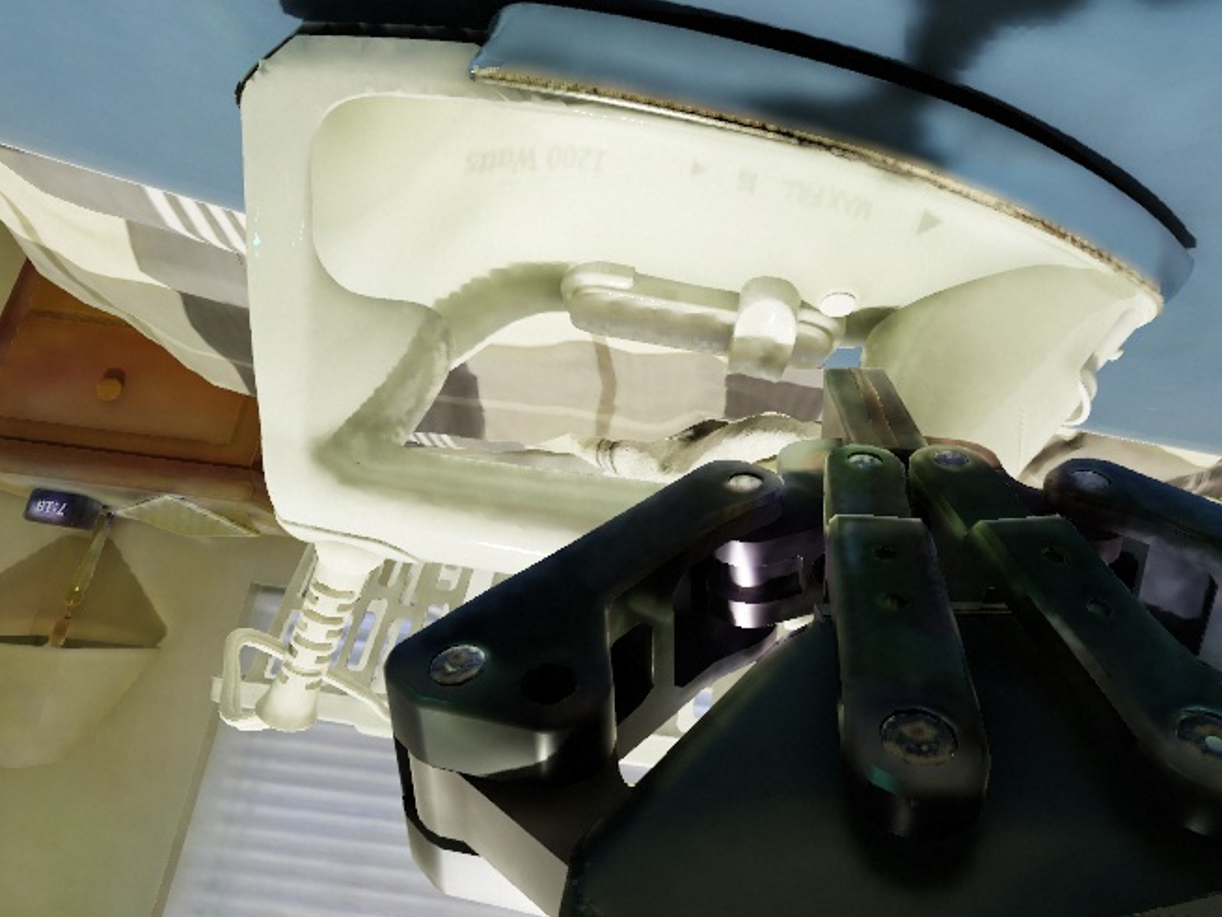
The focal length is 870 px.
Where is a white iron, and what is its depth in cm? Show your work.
Pixel: (716, 181)
Endpoints: (249, 313), (1164, 227)
Size in the image = sqrt((1164 - 249)^2 + (313 - 227)^2) = 919 px
Physical size: about 22.5 cm
Distance from the camera = focal length * physical size / size in the image = 870 * 22.5 / 919 = 21.3 cm
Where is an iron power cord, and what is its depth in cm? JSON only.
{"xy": [336, 563], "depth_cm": 20.1}
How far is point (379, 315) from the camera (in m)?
0.198
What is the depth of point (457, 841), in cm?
8.9
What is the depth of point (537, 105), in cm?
18.9
